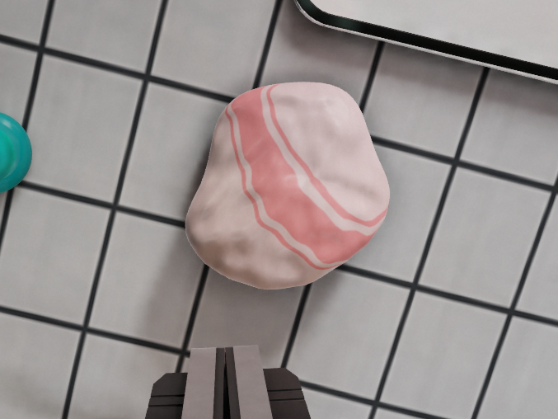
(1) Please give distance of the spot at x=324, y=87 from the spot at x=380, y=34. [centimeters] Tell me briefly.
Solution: A straight line from the spot at x=324, y=87 to the spot at x=380, y=34 would be 2.6cm long.
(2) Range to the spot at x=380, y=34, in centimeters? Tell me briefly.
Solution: From the lens, the spot at x=380, y=34 is about 26.3cm away.
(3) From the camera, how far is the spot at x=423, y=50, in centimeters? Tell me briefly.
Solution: The z-distance from the camera to the spot at x=423, y=50 is 26.9cm.
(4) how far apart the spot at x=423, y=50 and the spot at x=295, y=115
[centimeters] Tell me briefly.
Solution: Measured in 3D, the distance from the spot at x=423, y=50 to the spot at x=295, y=115 is 5.3cm.
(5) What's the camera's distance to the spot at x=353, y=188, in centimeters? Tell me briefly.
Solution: In this image, the depth of the spot at x=353, y=188 is roughly 25.5cm.
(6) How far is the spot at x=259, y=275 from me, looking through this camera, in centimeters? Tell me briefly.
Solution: In this image, the depth of the spot at x=259, y=275 is roughly 24.9cm.
